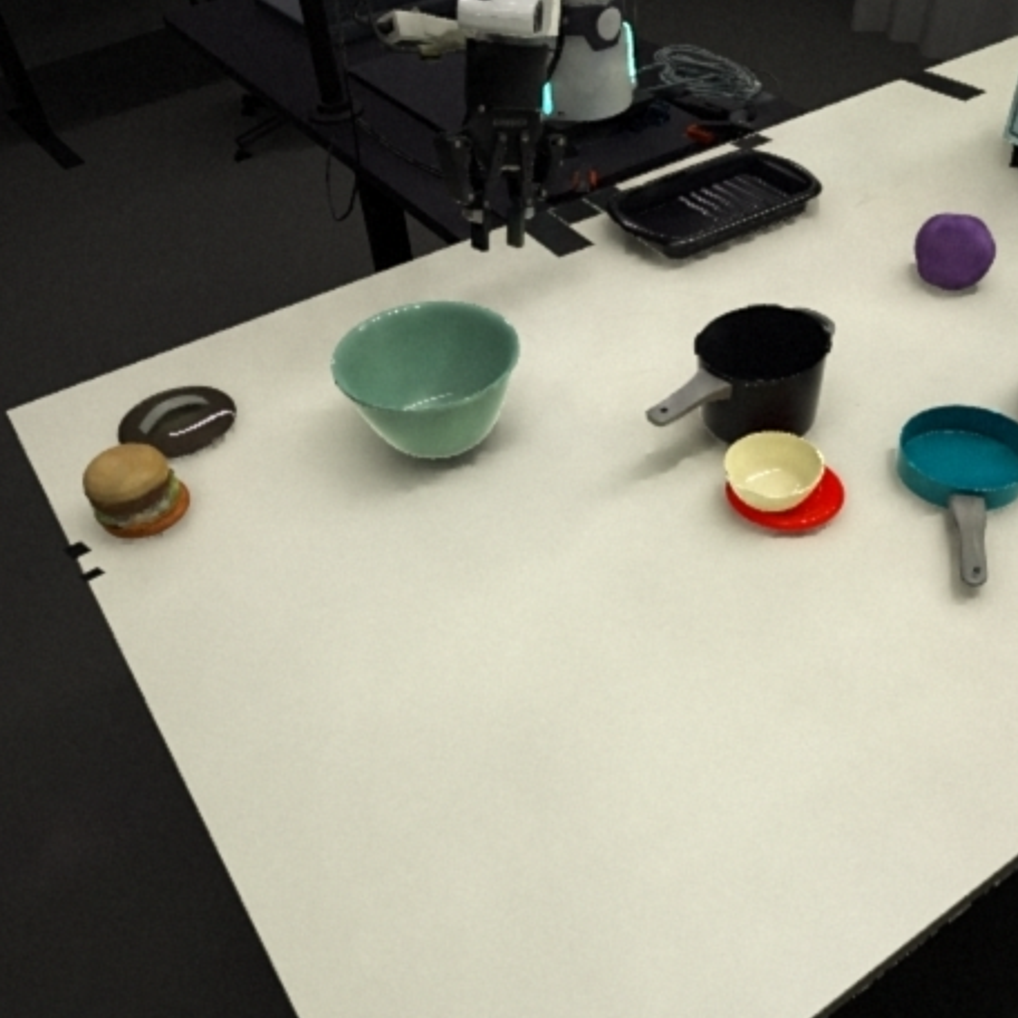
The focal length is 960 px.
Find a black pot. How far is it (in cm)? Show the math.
Position in the image: (771, 344)
Endpoints: (725, 441), (755, 303)
Span in pixels = √((755 - 725)² + (441 - 303)²) = 141 px
Physical span ≈ 13.1 cm
Distance = focal length × physical span / span in pixels = 960 × 13.1 / 141 = 89.2 cm
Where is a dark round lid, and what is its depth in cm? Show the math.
Position in the image: (168, 423)
Endpoints: (118, 434), (236, 410)
Span in pixels = √((236 - 118)² + (434 - 410)²) = 120 px
Physical span ≈ 11.3 cm
Distance = focal length × physical span / span in pixels = 960 × 11.3 / 120 = 90.4 cm
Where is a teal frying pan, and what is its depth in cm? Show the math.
Position in the image: (961, 465)
Endpoints: (895, 459), (1002, 506)
Span in pixels = √((1002 - 895)² + (506 - 459)²) = 117 px
Physical span ≈ 9.6 cm
Distance = focal length × physical span / span in pixels = 960 × 9.6 / 117 = 78.8 cm
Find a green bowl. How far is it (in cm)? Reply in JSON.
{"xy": [461, 376], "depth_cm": 93.1}
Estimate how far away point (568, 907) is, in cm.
60.2
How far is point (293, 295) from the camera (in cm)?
258.3
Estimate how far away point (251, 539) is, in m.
0.84
